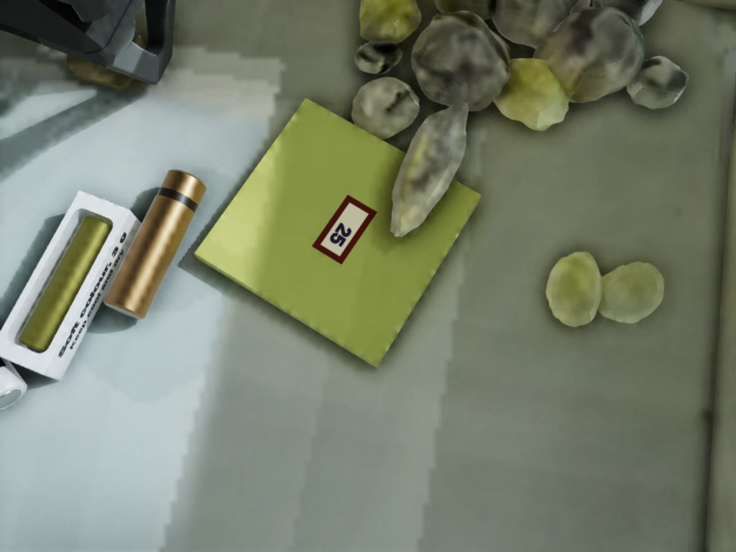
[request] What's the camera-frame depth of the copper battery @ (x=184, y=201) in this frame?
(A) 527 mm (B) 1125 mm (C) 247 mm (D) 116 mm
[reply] C
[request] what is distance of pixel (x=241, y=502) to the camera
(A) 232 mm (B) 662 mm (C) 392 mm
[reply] A
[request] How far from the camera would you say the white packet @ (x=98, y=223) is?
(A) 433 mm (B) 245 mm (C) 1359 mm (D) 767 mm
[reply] B
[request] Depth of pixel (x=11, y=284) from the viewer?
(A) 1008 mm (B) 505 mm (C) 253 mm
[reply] C
